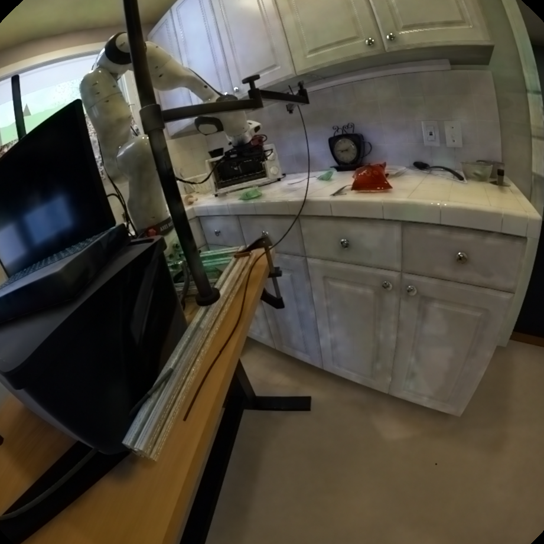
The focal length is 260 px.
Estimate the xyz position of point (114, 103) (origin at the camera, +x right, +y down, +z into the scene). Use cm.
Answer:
(-39.5, -42.6, 46.3)

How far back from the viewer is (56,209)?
0.351 metres

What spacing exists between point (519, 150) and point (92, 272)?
1.400 m

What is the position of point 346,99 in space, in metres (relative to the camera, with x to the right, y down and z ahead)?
(0.365, -0.850, 1.029)

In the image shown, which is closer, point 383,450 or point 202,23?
point 383,450

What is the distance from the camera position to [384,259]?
0.686 m

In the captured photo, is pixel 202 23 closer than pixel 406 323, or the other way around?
pixel 406 323

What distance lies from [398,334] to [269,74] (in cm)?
117.0

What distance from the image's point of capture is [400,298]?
72.4 centimetres

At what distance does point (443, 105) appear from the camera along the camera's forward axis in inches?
29.66

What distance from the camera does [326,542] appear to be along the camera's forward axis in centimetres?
51.4

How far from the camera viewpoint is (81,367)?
21.5 cm

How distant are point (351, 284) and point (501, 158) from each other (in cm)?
88.0

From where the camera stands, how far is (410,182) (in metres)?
0.739

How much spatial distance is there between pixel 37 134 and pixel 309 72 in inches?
38.30

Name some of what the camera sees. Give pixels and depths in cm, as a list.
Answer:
- cabinet door (355, 349): 94.0 cm
- black clock (345, 152): 112.4 cm
- drawer (351, 241): 73.3 cm
- laptop (44, 184): 32.5 cm

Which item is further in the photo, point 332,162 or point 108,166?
point 332,162

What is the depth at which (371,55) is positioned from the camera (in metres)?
0.635
